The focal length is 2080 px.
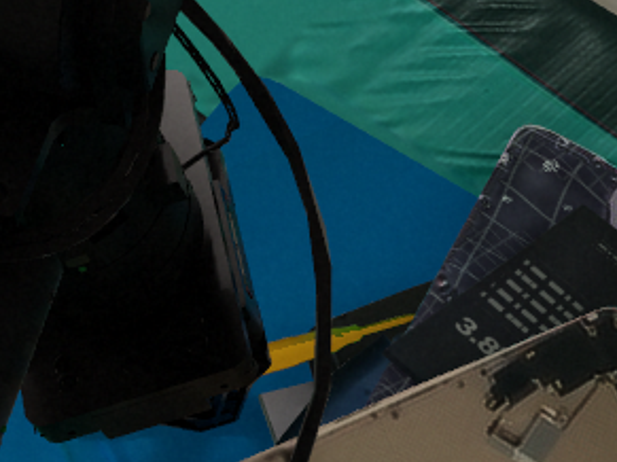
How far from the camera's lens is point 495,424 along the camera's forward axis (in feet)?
2.054

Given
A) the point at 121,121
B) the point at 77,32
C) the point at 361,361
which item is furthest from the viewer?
the point at 361,361

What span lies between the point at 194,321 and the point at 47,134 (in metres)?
0.115

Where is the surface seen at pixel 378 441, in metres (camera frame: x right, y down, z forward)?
(0.021, 0.063, 0.622)

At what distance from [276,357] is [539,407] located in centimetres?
9.3

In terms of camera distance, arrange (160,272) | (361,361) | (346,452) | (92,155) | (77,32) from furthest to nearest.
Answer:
(361,361), (346,452), (160,272), (92,155), (77,32)

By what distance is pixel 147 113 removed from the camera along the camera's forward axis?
476 mm

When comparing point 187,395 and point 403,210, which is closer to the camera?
point 187,395

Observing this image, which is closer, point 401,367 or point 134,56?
point 134,56

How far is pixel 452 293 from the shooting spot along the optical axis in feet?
2.206

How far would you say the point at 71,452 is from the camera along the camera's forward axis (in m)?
0.680

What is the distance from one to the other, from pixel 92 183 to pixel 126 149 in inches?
1.88

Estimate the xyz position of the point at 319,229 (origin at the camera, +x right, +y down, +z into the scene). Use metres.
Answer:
(0.003, 0.000, 0.500)

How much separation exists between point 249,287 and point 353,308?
126mm

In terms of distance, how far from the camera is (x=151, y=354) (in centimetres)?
57.2

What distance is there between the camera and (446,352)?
647 mm

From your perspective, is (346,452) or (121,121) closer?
(121,121)

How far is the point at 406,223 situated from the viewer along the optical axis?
73.0 cm

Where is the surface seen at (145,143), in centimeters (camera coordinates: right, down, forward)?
(-3.7, -2.0, 47.5)

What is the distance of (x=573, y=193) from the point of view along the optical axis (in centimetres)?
71.6

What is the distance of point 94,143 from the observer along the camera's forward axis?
51.2 cm

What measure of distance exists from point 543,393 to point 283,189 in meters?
0.147
